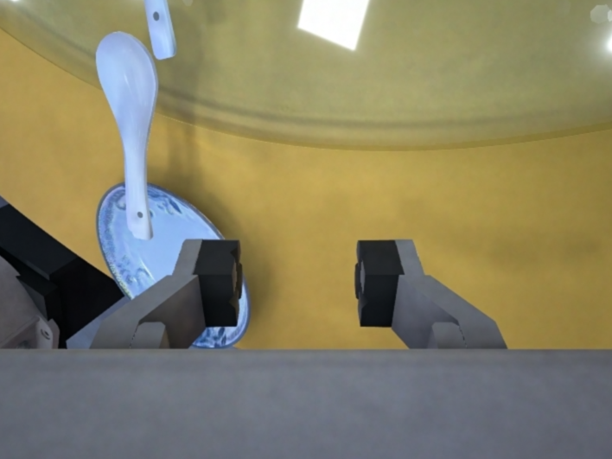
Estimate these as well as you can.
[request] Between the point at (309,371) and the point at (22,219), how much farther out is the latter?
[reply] approximately 55.8 centimetres
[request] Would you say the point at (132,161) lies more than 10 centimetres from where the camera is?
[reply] yes
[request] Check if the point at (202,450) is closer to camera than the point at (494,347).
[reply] yes
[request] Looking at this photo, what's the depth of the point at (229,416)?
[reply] approximately 7.6 centimetres
